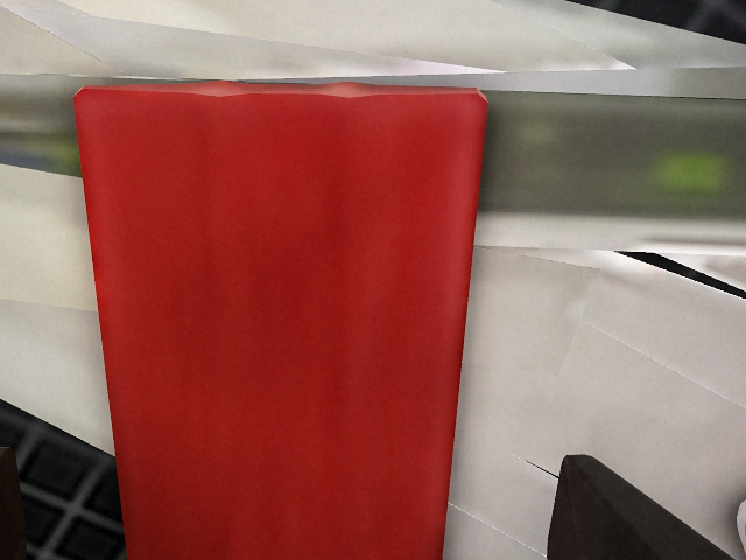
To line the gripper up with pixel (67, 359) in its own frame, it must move 1 mm up.
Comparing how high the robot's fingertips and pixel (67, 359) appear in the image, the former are lower.
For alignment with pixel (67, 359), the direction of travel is left.
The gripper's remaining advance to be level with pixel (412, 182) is 18 mm.
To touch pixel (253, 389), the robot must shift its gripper 5 mm left, 0 mm up and 19 mm forward.
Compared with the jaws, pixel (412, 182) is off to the right.
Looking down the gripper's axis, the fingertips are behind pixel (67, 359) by 25 mm.
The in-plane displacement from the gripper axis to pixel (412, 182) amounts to 13 mm right and 28 mm up.
